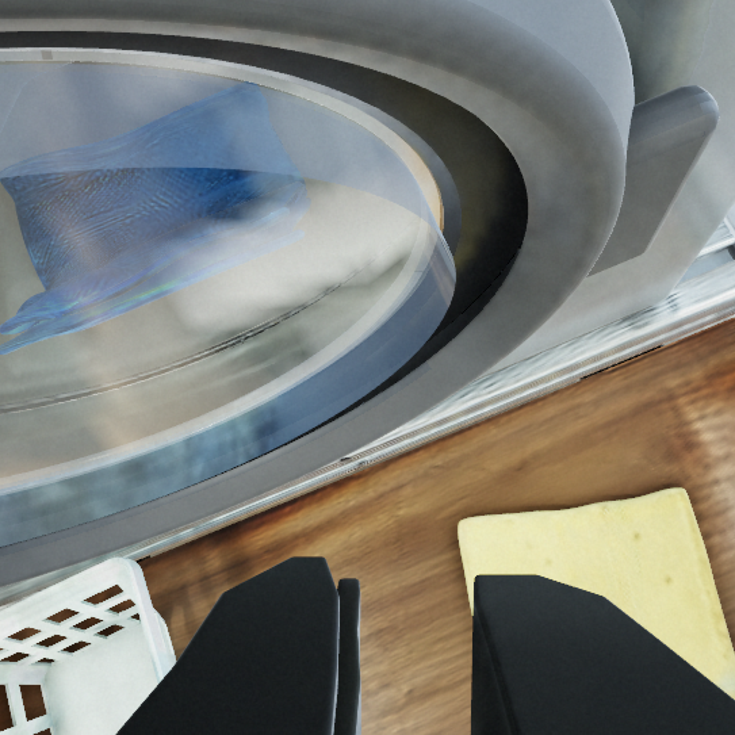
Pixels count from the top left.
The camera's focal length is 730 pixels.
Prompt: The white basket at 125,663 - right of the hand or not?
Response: no

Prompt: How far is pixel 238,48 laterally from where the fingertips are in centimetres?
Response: 2.0 left

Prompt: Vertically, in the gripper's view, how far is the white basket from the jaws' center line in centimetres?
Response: 16.7 down

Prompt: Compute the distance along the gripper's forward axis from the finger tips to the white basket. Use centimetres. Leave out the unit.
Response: 23.3

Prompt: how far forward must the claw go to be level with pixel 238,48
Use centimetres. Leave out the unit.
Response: 2.2

